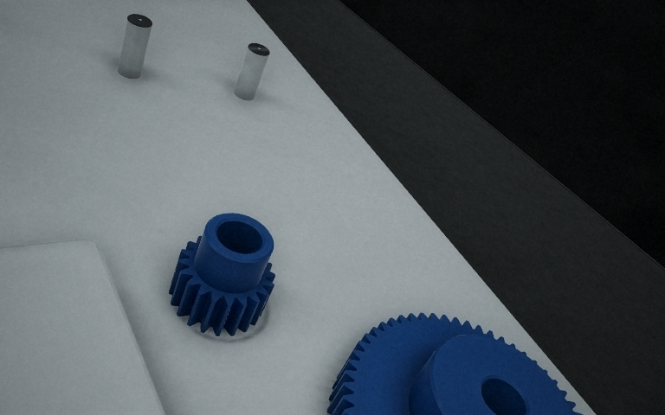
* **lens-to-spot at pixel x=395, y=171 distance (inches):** 10
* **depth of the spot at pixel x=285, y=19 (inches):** 12
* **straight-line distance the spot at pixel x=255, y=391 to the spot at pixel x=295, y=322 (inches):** 1
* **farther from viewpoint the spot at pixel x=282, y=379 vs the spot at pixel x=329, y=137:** spot at pixel x=329, y=137
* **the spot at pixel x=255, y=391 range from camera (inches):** 5
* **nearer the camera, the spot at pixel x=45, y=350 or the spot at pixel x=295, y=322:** spot at pixel x=45, y=350
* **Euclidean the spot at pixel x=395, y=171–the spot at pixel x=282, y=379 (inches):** 5
